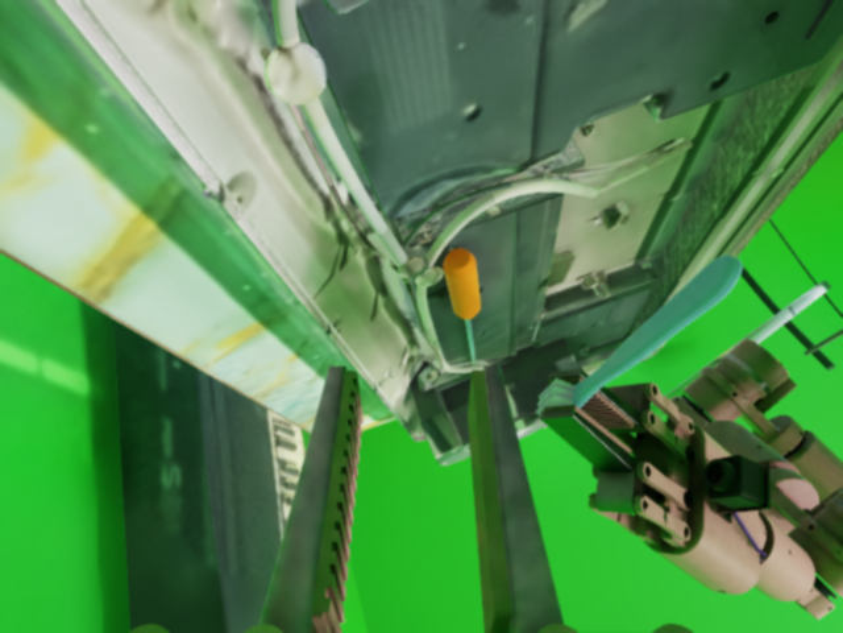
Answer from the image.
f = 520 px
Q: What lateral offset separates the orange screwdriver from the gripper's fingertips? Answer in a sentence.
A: To line the gripper up with the orange screwdriver, it needs to move 3.2 cm to the right.
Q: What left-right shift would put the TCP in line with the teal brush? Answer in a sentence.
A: Measured left/right from the fingertips, the teal brush sits 9.3 cm to the right.
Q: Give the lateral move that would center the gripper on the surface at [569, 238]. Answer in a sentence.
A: The lateral offset of the surface at [569, 238] from the gripper fingertips is 13.3 cm to the right.
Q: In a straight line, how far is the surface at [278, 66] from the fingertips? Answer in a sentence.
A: The distance from the fingertips to the surface at [278, 66] is 11.3 cm.
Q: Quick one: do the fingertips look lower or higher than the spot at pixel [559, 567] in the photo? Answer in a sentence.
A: The fingertips are higher in the photo.
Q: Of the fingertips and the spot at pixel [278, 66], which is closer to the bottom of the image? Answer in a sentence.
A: The fingertips are nearer the bottom of the image than the spot at pixel [278, 66].
